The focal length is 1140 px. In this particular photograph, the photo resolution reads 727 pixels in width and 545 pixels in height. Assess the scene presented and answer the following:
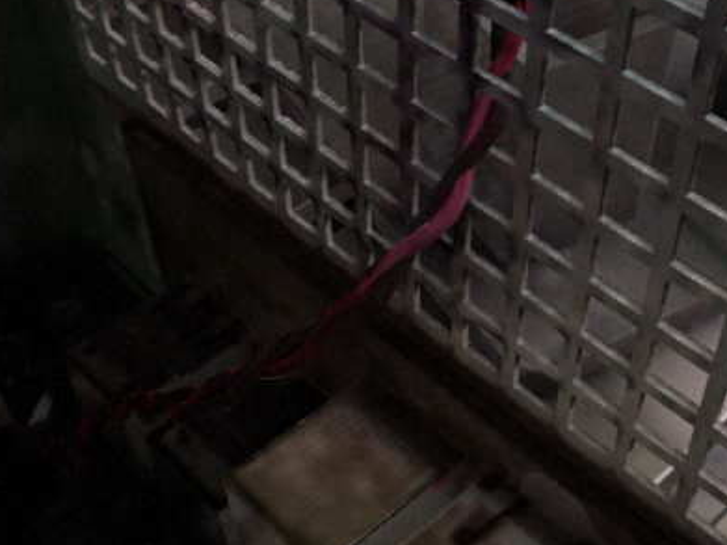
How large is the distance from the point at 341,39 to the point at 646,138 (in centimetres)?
7.7

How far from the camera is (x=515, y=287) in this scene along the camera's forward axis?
9.1 cm

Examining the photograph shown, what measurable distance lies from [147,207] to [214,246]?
0.050ft

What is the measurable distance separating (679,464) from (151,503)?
0.073m

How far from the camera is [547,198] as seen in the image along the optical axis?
82 millimetres

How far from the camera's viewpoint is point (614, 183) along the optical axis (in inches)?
7.14

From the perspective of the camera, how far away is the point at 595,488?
9.7 cm

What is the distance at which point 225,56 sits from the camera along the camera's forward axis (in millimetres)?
108

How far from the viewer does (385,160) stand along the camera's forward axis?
8.03 inches

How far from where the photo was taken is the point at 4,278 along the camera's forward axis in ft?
0.543

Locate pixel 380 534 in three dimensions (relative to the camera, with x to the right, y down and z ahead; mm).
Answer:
(2, 24, 105)

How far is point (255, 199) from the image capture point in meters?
0.120

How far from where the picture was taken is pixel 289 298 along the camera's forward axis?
12.2 centimetres

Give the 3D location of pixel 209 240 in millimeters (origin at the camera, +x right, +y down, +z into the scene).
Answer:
(-18, -4, 131)

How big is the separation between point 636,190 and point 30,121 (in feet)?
0.311

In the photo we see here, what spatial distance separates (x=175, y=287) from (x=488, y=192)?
6.0cm

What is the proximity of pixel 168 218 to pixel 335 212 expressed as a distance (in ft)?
0.120

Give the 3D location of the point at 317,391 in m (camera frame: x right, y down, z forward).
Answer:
(-0.005, 0.014, 0.130)
